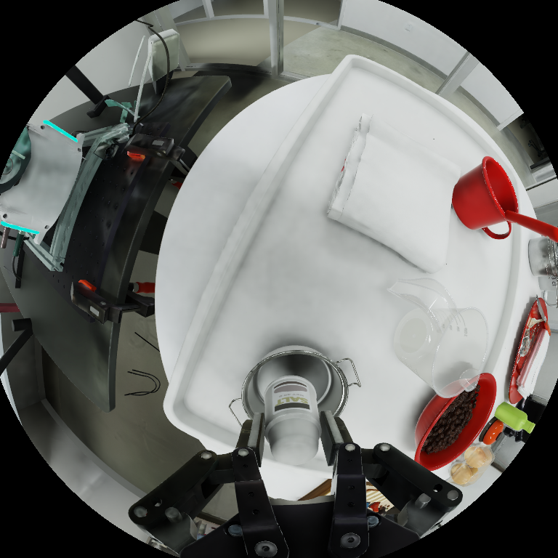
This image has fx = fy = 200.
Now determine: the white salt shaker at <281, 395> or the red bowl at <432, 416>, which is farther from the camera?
red bowl

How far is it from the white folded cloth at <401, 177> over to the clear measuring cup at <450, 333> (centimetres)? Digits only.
18.4

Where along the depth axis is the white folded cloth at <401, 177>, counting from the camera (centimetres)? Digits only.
17.8

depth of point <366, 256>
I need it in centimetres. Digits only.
20.4

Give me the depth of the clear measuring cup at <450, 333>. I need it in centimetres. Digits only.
16.8

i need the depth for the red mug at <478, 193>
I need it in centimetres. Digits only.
14.7

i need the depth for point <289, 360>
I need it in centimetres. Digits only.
20.0

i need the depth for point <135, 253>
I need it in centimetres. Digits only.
21.7

